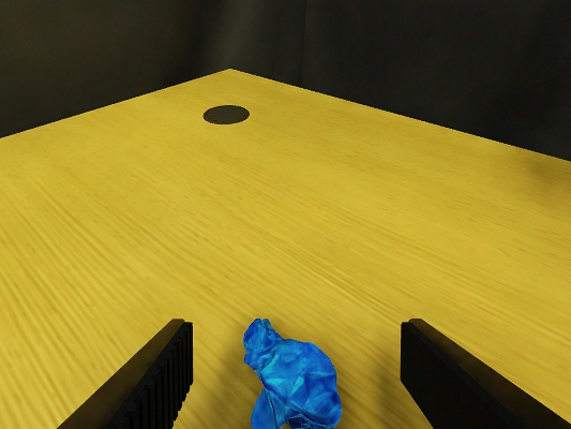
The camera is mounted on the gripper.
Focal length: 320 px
Where along the depth axis is the surface at x=45, y=366, counting from the camera? Answer in millimeters.
Roughly 160mm.
What's the camera's distance to the blue crumpled paper at x=287, y=396? Answer in millimeters.
Roughly 135mm.
Of the surface at x=39, y=400 and the surface at x=170, y=272, which one is farther from the camera?
Farther: the surface at x=170, y=272
In three-dimensional space, how far apart are the blue crumpled paper at x=287, y=396 and the surface at x=45, y=366? Answer in millimeters.
About 127mm, straight-line.
Tell me the distance from the viewpoint to the surface at x=133, y=274. Answer in millimeters.
About 208mm.
please estimate depth for the surface at x=48, y=407
Answer in millimeters.
About 146mm from the camera.
How far back from the lens is the surface at x=261, y=358? Answer in millimeters.
Its depth is about 141mm.
Need depth of the surface at x=189, y=87 from the camera. Answer in millimeters.
487mm from the camera.
